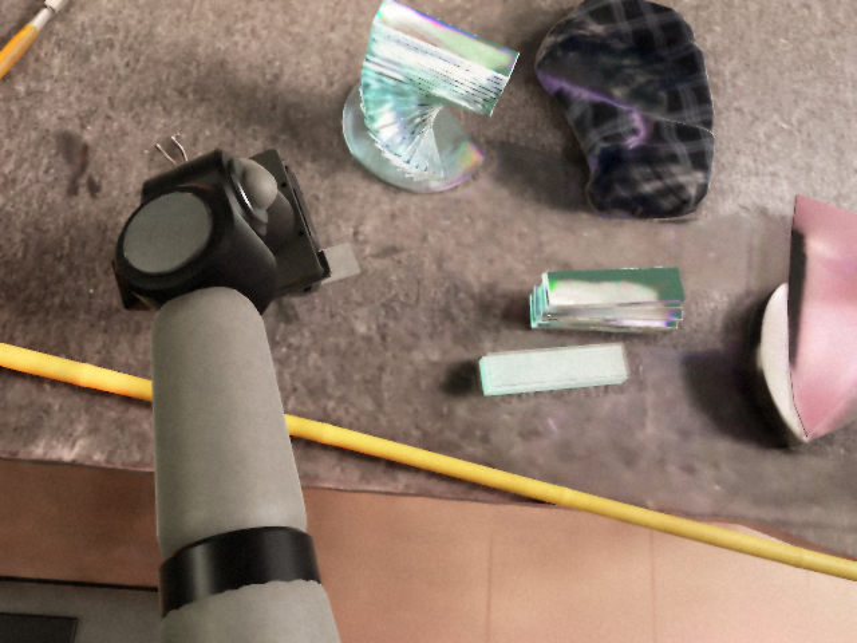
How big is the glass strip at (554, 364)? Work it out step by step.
Real span ≈ 11.8 cm
Opposite edges: (488, 370), (626, 359)
Apparent span = √((626 − 488)² + (370 − 359)²) = 138 px
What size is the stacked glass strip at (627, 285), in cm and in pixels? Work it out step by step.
Real span ≈ 11.7 cm
Opposite edges: (547, 289), (681, 283)
Apparent span = √((681 − 547)² + (289 − 283)²) = 134 px
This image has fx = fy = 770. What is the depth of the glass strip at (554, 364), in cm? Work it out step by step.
Distance from the camera = focal length × real span ÷ apparent span = 770 × 11.8 ÷ 138 = 65.8 cm
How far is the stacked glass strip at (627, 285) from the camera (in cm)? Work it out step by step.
Distance from the camera = focal length × real span ÷ apparent span = 770 × 11.7 ÷ 134 = 67.2 cm
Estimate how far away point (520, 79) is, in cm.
75.2
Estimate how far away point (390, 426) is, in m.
0.620
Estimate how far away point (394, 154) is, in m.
0.663
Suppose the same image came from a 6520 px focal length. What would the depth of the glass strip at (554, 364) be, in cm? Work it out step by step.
Distance from the camera = focal length × real span ÷ apparent span = 6520 × 11.8 ÷ 138 = 557.5 cm
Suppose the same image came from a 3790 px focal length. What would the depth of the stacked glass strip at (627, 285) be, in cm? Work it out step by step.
Distance from the camera = focal length × real span ÷ apparent span = 3790 × 11.7 ÷ 134 = 330.9 cm
